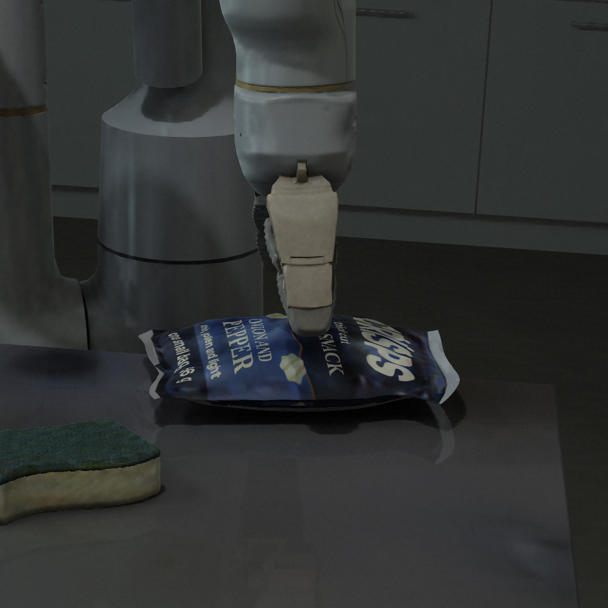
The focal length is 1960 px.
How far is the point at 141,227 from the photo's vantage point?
1579mm

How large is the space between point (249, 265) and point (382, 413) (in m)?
0.34

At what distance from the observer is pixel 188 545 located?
3.592 ft

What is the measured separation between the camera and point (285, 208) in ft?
4.10

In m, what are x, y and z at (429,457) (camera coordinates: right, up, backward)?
(0.080, -0.098, -1.242)

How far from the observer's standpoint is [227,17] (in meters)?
1.25

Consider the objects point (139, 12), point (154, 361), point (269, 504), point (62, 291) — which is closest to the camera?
point (269, 504)

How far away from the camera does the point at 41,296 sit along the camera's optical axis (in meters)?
1.59

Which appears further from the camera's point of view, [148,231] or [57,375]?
[148,231]

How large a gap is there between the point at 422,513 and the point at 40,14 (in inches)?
24.10

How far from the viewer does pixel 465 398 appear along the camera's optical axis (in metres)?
1.35

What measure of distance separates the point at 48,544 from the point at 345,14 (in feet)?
1.31

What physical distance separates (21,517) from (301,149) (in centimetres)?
30.6

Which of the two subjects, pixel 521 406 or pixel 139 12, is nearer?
pixel 521 406

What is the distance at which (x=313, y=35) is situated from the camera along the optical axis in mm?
1241

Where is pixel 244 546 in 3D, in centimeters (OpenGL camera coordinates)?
(-3.4, -13.6, -109.7)

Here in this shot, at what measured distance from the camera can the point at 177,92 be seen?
1583mm
